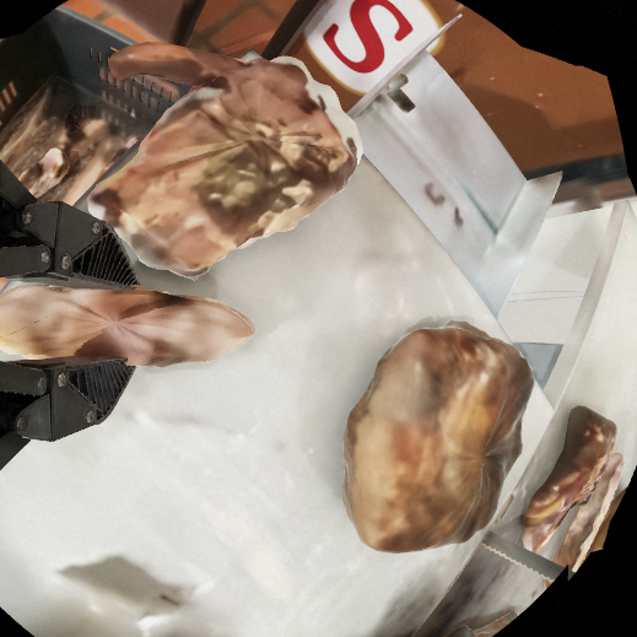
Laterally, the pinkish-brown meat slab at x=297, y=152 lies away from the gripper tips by 8.4 cm right.
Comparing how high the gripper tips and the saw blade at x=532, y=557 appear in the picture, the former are higher.
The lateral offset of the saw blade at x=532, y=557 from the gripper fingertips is 28.0 cm right.
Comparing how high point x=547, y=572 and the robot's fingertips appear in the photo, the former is lower.
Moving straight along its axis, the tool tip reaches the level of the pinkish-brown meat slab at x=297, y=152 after 3.2 cm.
